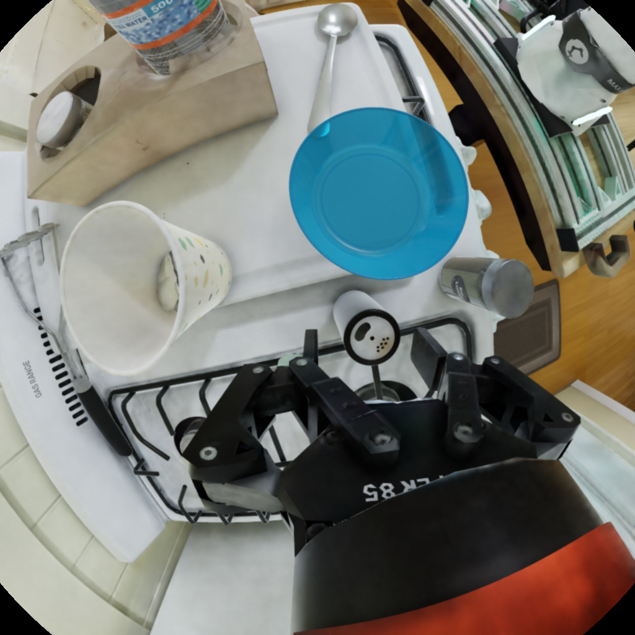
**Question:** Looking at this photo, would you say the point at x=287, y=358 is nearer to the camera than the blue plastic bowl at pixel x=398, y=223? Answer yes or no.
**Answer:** yes

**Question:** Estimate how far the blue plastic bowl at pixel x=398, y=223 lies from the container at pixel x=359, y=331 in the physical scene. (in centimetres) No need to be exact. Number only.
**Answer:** 10

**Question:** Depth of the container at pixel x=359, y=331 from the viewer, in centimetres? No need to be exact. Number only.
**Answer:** 18

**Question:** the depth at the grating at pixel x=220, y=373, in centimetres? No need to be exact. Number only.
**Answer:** 28

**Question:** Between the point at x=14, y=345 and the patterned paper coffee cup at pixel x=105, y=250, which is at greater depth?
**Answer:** point at x=14, y=345

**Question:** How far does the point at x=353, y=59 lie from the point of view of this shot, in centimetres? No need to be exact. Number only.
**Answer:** 18

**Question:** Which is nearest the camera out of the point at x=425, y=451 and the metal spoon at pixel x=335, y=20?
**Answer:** point at x=425, y=451

